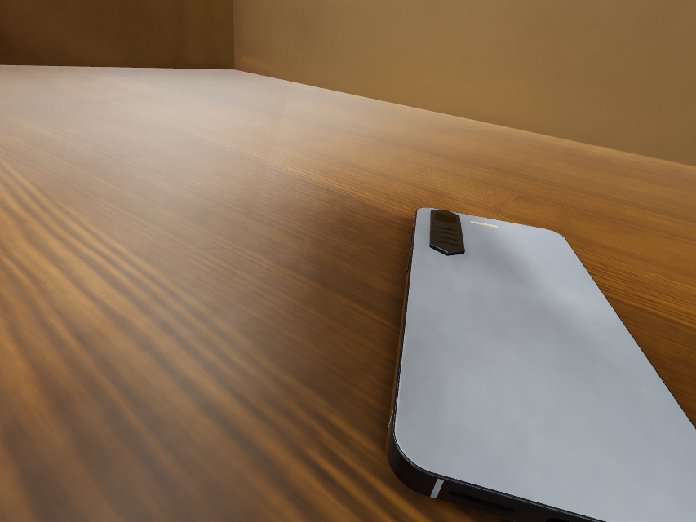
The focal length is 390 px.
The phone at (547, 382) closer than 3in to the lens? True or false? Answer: False.
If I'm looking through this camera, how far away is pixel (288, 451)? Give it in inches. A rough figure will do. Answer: ~3in.
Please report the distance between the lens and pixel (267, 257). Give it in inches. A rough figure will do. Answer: ~6in.
